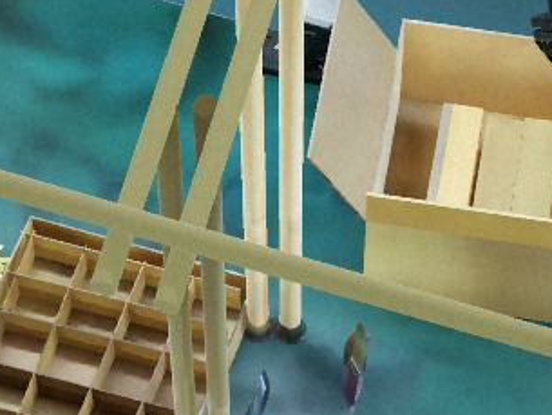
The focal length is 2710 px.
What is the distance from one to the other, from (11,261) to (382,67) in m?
0.599

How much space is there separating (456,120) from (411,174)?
0.130 metres

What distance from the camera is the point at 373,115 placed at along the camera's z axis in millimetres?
3816

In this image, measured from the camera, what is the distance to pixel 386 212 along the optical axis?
12.160 ft

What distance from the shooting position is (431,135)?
13.353 feet

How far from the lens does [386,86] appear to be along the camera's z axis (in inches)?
151.89

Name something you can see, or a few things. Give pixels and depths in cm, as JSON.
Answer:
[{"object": "brown cardboard box", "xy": [498, 196], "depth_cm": 389.0}]

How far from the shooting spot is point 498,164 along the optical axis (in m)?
3.918

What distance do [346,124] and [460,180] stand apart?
23.8 cm

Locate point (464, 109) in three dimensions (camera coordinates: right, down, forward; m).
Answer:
(0.275, -0.143, 3.961)

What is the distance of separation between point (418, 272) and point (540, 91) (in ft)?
1.199

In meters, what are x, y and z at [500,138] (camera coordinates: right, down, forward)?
(0.326, -0.100, 3.940)

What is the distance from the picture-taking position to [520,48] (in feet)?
12.902

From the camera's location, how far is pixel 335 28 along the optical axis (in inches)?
148.18

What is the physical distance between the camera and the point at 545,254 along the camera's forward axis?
374.9cm

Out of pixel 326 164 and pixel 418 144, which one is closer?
pixel 326 164

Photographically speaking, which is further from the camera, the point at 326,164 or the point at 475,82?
the point at 475,82

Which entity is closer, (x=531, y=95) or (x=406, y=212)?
(x=406, y=212)
